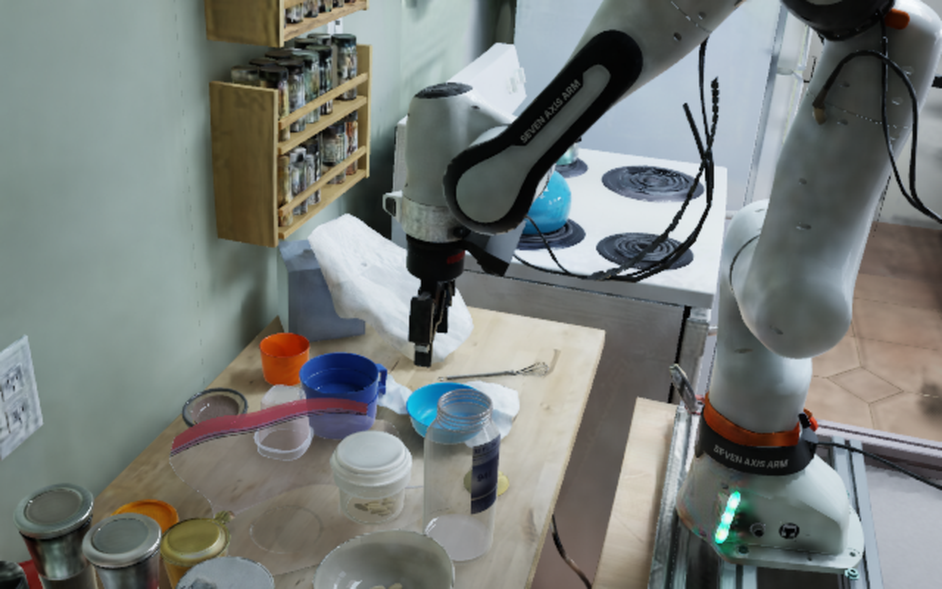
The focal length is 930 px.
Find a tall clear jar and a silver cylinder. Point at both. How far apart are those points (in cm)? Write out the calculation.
Tall clear jar: at (473, 452), depth ≈ 98.9 cm
Silver cylinder: at (136, 563), depth ≈ 77.5 cm
Gap in the image plane ≈ 28.6 cm
Depth gap = 98.9 - 77.5 = 21.4 cm
Total distance = √(gap in the image plane² + depth gap²) = √(28.6² + 21.4²) = 35.7 cm
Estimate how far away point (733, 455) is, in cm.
107.3
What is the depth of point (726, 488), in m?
1.091
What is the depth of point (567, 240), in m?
1.917
